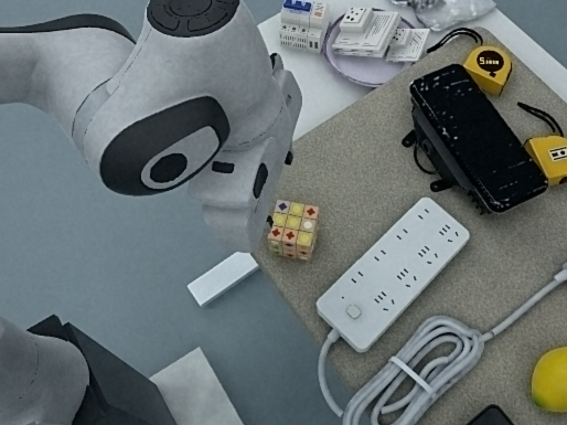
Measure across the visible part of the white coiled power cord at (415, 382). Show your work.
Real span ≈ 7.0 cm
Edges: (390, 358), (434, 401)
Span in the image = √((434 - 390)² + (401 - 358)²) = 62 px
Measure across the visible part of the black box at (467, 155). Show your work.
Real span ≈ 22.7 cm
Edges: (412, 81), (508, 209)
Span in the image = √((508 - 412)² + (209 - 81)²) = 160 px
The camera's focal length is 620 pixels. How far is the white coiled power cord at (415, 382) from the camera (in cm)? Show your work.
Depth = focal length × real span / span in the image = 620 × 7.0 / 62 = 70.0 cm
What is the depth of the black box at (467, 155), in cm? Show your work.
Depth = focal length × real span / span in the image = 620 × 22.7 / 160 = 88.0 cm
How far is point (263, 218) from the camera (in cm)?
64.0
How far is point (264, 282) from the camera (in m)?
1.620
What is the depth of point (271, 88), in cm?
55.4
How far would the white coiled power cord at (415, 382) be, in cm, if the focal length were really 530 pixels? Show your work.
Depth = focal length × real span / span in the image = 530 × 7.0 / 62 = 59.8 cm
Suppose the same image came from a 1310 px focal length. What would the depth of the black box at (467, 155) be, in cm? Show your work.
Depth = focal length × real span / span in the image = 1310 × 22.7 / 160 = 185.9 cm
